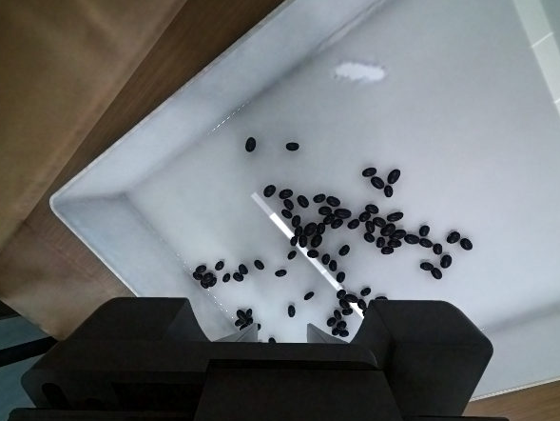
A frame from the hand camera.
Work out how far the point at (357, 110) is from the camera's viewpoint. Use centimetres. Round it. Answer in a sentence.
The distance from the camera to the point at (357, 110) is 11cm.
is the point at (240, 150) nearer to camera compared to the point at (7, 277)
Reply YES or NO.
YES.
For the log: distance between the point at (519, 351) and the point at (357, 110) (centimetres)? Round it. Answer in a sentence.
The distance from the point at (519, 351) to the point at (357, 110) is 20cm.
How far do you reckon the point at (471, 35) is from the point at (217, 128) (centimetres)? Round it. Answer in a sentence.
A string stretched from the point at (471, 35) to the point at (217, 128) would measure 14cm.
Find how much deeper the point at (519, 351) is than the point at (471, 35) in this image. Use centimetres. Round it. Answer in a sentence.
Relative to the camera, the point at (519, 351) is deeper than the point at (471, 35) by 5cm.
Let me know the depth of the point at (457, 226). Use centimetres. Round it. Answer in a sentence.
In camera coordinates, the point at (457, 226) has a depth of 13cm.
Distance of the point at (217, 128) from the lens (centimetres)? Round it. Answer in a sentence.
From the lens, the point at (217, 128) is about 12cm away.
